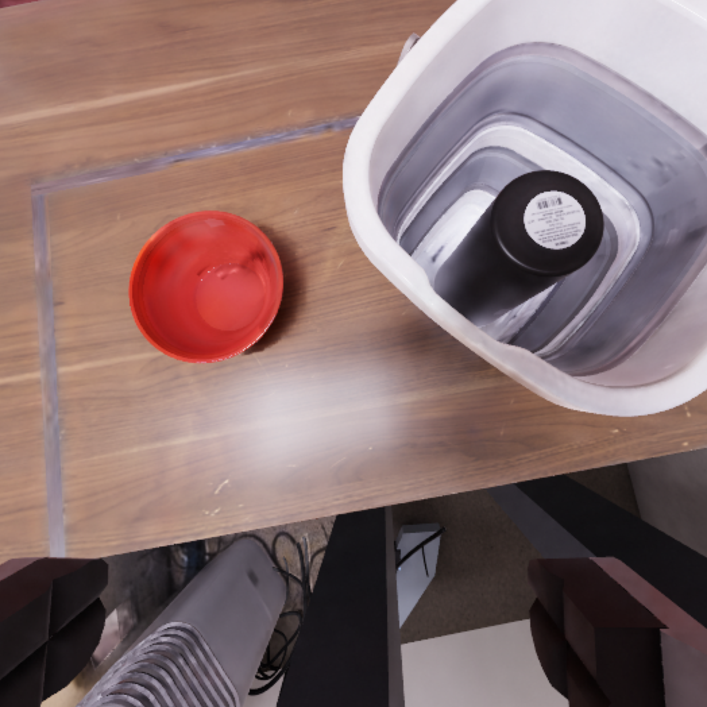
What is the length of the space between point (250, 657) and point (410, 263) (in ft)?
3.992

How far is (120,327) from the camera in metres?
0.390

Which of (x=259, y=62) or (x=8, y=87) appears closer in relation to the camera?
(x=259, y=62)

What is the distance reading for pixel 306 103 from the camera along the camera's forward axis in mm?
377

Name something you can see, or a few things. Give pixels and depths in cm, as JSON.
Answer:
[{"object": "red bowl", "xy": [207, 263], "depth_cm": 37.0}, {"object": "black cup", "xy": [553, 242], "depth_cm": 17.3}]

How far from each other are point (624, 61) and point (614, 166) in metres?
0.071

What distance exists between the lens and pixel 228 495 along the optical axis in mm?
368

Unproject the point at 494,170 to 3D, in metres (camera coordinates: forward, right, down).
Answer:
(0.291, 0.150, -0.193)

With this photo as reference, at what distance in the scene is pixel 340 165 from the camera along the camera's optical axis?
14.53 inches

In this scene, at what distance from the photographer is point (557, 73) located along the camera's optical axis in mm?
200

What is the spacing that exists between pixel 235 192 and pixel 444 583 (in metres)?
1.403

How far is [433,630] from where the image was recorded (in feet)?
3.807

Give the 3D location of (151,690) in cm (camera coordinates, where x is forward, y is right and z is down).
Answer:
(71.9, -41.1, 69.7)

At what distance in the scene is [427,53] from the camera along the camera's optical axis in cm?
15.7

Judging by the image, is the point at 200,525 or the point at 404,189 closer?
the point at 404,189

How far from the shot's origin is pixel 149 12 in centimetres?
40.6

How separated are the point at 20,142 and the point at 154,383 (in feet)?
1.219

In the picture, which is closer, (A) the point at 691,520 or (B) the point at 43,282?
(B) the point at 43,282
